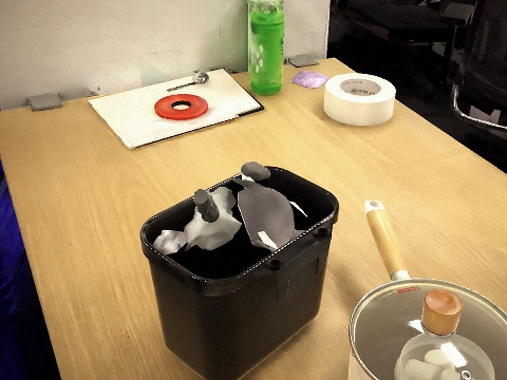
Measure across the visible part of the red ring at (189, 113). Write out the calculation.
Physical size ≈ 9.8 cm
Edges: (154, 107), (208, 107)
Size in the image = 208 - 154 = 54 px
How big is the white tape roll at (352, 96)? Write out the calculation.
Physical size ≈ 13.1 cm
Edges: (324, 96), (393, 102)
Size in the image = √((393 - 324)² + (102 - 96)²) = 69 px
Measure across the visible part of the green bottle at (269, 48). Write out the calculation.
Physical size ≈ 6.1 cm
Edges: (251, 48), (282, 48)
Size in the image = 282 - 251 = 31 px
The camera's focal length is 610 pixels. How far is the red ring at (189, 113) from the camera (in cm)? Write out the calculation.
Distance = focal length · physical size / size in the image = 610 · 9.8 / 54 = 110.7 cm
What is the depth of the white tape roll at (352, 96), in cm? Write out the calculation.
Distance = focal length · physical size / size in the image = 610 · 13.1 / 69 = 115.8 cm
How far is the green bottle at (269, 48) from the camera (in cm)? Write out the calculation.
Distance = focal length · physical size / size in the image = 610 · 6.1 / 31 = 120.0 cm
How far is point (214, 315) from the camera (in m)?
0.557
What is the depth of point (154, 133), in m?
1.064
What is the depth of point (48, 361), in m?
1.568
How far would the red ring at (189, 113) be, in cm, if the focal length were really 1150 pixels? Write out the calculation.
Distance = focal length · physical size / size in the image = 1150 · 9.8 / 54 = 208.7 cm
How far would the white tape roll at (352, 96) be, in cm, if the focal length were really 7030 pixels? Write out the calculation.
Distance = focal length · physical size / size in the image = 7030 · 13.1 / 69 = 1334.7 cm
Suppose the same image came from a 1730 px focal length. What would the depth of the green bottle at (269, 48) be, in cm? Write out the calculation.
Distance = focal length · physical size / size in the image = 1730 · 6.1 / 31 = 340.4 cm
